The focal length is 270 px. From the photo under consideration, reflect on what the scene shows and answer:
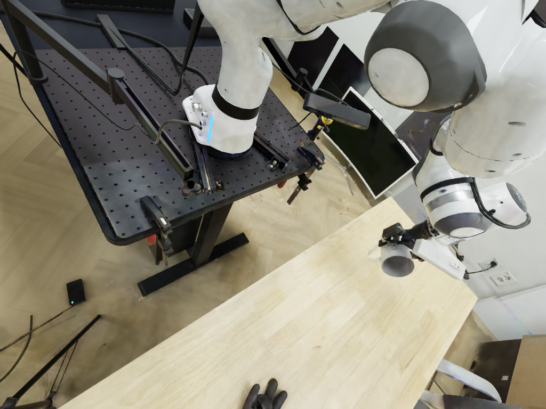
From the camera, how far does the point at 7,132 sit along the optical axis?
1.385m

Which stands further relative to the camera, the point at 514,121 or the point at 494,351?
the point at 494,351

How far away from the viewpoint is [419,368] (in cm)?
79.4

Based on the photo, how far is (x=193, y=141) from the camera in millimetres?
697

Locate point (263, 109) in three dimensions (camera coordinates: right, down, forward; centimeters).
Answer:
(-3.2, -32.5, 91.3)

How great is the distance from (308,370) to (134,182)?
629mm

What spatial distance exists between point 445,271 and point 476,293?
1.793 m

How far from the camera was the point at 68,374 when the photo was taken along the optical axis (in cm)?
100.8

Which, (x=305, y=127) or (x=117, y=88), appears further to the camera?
(x=305, y=127)

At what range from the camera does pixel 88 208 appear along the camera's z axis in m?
1.337

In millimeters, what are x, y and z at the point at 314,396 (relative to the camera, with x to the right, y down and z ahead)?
(101, 472, 653)

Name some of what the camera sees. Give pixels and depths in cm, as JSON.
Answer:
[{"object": "mug", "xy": [399, 259], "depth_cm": 79.8}, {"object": "power brick", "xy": [74, 293], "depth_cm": 111.6}, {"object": "black glove", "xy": [265, 403], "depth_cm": 58.8}]

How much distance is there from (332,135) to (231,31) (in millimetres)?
1809

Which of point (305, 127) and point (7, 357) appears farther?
point (305, 127)

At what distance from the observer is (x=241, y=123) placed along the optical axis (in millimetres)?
640

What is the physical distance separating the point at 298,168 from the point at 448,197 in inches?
16.38

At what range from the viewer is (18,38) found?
57.0 cm

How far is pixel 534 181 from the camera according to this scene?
1.511 metres
